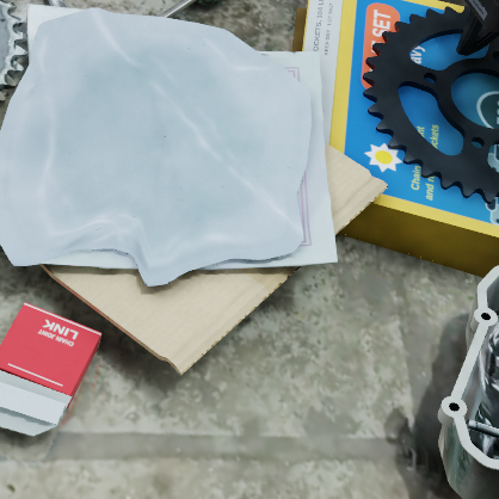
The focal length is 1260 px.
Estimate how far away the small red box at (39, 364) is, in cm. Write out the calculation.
True span ~ 7.7 cm
Endpoints: (7, 429), (63, 317)
Span in the image = sqrt((63 - 7)**2 + (429 - 317)**2) = 125 px
Distance from the camera = focal length * true span / span in the image = 1260 * 7.7 / 125 = 77.6 cm
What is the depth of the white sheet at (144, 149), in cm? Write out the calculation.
True span ~ 20.7 cm
Endpoints: (1, 127), (303, 174)
Span in the image = sqrt((303 - 1)**2 + (174 - 127)**2) = 306 px
Distance from the camera = focal length * true span / span in the image = 1260 * 20.7 / 306 = 85.2 cm
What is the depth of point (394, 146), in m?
0.90
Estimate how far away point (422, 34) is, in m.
0.98
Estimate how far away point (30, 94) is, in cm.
87.2
